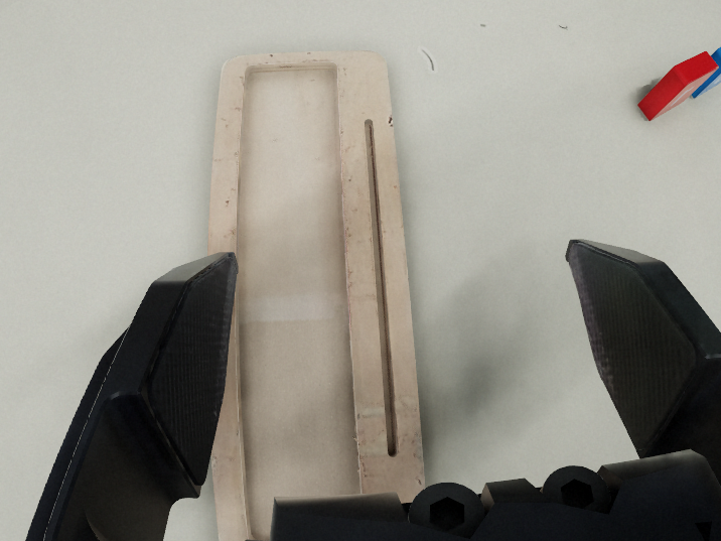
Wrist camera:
Of point [130, 195] and point [471, 29], which lies nearer to the camera?
A. point [471, 29] B. point [130, 195]
B
How far would I have to move to get from point [272, 301] to point [130, 195] in a straight line?
A. 6.6cm B. 4.0cm
A
Point [572, 362] is how far from the camera?
A. 15.1cm B. 8.8cm
A
If you measured from the camera, would point [166, 315] or point [445, 312] be closer?
A. point [166, 315] B. point [445, 312]
A
Let me know the depth of point [272, 301].
A. 14.8cm B. 24.4cm
A
distance from camera to point [71, 85]?
A. 6.9cm B. 10.7cm C. 26.1cm D. 16.7cm
D
